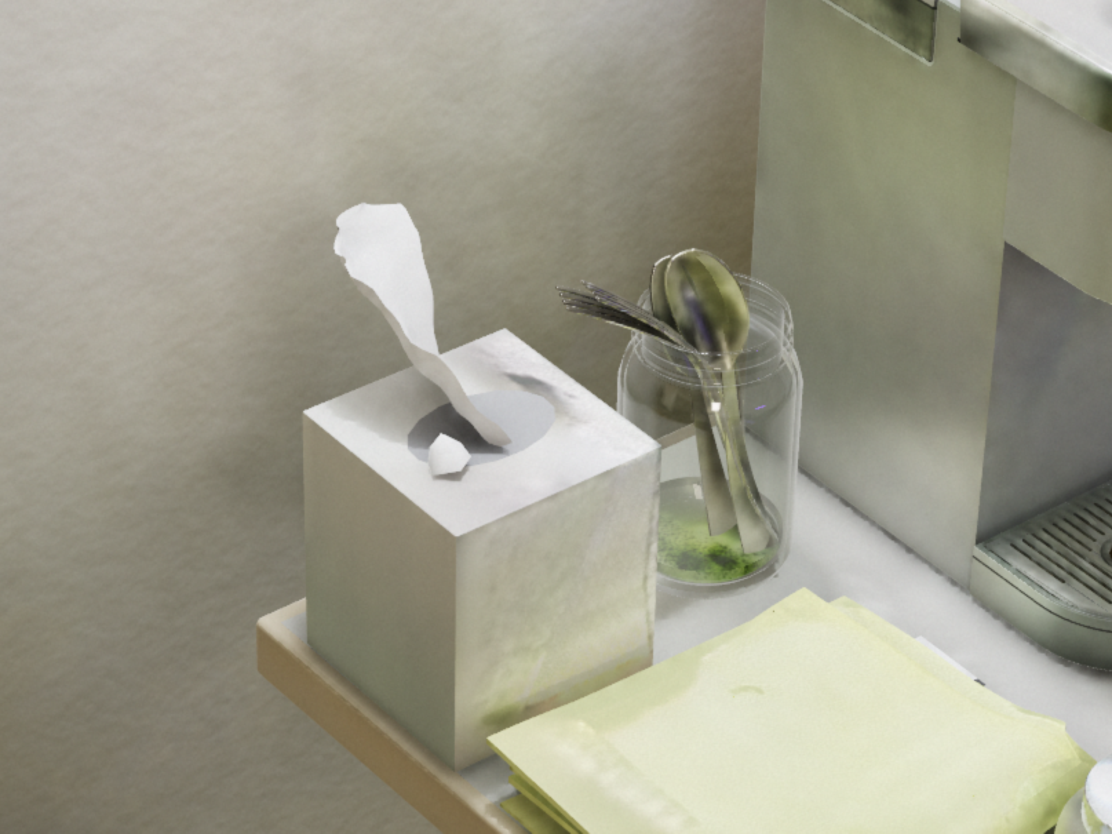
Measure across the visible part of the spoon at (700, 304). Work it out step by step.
Real size ≈ 3.4 cm
Edges: (671, 314), (742, 290)
Apparent size = sqrt((742 - 671)^2 + (314 - 290)^2) = 75 px
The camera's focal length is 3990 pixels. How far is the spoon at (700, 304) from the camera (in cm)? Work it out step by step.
Depth = focal length * real size / apparent size = 3990 * 3.4 / 75 = 180.9 cm
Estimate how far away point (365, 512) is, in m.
1.708
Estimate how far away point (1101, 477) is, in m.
1.868
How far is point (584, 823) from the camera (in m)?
1.660
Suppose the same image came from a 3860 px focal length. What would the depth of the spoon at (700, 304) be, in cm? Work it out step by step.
Depth = focal length * real size / apparent size = 3860 * 3.4 / 75 = 175.0 cm
